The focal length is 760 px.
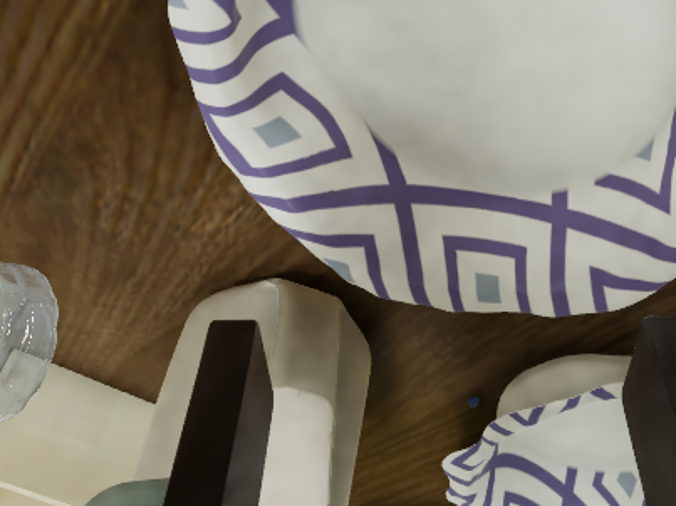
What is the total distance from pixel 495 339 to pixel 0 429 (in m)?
0.222

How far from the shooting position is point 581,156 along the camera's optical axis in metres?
0.216

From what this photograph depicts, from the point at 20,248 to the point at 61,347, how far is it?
70 mm

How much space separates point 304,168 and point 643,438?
0.419 feet

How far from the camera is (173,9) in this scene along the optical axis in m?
0.188

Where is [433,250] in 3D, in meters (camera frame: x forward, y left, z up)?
(0.228, -0.029, 0.001)

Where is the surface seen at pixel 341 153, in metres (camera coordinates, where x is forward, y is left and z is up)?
(0.224, -0.001, 0.029)

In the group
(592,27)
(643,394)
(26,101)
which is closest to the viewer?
(643,394)

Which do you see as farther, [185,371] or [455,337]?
[455,337]

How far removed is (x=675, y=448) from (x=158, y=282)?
25.1 cm

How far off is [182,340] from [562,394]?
14.8 centimetres

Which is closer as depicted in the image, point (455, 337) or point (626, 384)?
point (626, 384)

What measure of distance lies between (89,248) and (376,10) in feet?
0.534

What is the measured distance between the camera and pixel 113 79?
0.246 m

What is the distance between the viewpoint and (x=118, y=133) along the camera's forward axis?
26.2 centimetres

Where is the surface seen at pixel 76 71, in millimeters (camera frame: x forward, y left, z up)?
(246, 81, 56)

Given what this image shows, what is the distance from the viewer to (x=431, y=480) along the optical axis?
0.412 metres

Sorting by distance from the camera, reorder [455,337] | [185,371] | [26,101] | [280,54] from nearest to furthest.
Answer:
[280,54] → [26,101] → [185,371] → [455,337]

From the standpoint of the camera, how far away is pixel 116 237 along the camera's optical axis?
11.94 inches

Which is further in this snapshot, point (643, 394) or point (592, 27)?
point (592, 27)

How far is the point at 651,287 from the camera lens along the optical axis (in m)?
0.203

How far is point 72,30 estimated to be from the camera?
0.770ft

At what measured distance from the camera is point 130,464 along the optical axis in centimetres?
37.3
